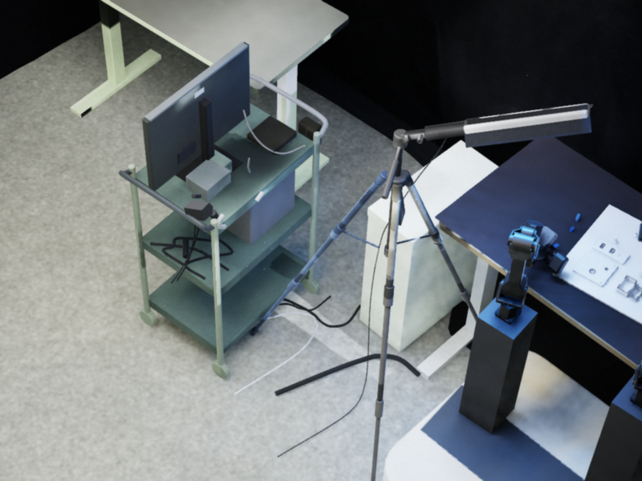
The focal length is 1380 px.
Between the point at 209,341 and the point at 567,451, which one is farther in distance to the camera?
the point at 209,341

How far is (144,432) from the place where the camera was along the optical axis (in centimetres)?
506.6

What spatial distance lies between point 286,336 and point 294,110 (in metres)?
0.902

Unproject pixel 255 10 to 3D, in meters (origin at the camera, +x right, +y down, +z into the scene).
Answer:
(-0.253, -0.891, 5.320)

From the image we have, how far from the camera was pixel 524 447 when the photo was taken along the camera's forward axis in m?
4.728

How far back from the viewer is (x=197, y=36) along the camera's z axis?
5213mm

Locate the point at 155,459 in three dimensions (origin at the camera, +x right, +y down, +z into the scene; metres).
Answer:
(-0.600, 0.795, 4.994)

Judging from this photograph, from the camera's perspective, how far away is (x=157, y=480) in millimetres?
4940

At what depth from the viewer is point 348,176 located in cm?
592.5

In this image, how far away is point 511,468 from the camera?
4.672 metres

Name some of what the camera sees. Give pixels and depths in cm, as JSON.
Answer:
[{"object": "cart", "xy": [189, 294], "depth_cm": 527.8}, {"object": "monitor", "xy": [187, 139], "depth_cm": 460.4}, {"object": "light stand", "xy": [547, 121], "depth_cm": 399.8}, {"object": "grey box", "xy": [218, 182], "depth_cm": 465.4}]

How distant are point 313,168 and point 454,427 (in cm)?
104.8

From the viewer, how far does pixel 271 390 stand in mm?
5202

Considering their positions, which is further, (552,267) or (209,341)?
(209,341)

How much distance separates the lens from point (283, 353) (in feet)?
17.433

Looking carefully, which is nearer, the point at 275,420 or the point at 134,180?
the point at 134,180

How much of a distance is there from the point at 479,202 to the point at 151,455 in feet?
4.939

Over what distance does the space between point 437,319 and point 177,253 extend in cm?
111.4
